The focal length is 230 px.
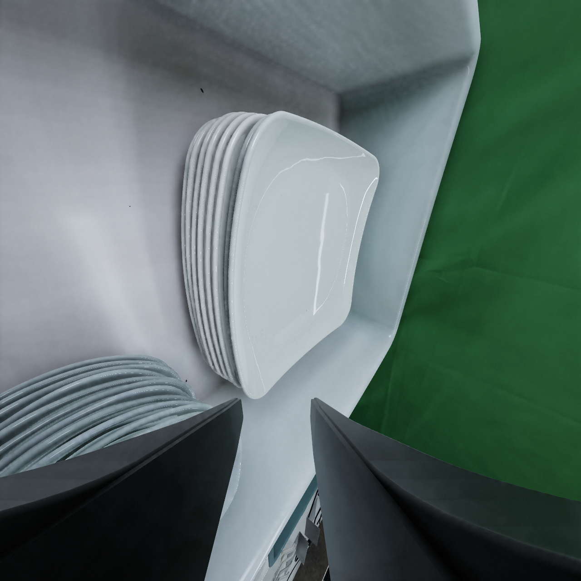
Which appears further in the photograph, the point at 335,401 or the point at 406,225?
the point at 406,225

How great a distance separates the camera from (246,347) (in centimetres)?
20.6

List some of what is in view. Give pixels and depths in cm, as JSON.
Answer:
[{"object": "white plate", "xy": [301, 172], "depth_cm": 19.9}]

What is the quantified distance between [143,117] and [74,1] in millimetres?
49

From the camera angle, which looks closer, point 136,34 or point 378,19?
point 136,34

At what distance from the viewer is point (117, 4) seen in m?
0.128

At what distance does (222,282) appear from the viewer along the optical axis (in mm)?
183

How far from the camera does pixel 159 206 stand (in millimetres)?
177

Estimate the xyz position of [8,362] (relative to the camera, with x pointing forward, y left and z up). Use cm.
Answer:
(13.8, 16.7, -4.3)

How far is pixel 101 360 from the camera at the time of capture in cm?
15.3

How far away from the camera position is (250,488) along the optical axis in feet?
0.703

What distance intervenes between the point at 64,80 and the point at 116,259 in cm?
9.8

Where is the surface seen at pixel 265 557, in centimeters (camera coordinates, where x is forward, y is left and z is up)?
(18.6, 2.0, -21.3)

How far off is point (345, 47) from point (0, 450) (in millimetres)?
336

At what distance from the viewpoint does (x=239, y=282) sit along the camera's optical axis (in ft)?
0.583

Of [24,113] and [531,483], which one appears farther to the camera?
[531,483]

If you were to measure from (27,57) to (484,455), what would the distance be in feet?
2.285

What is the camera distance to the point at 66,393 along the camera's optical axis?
12.3 cm
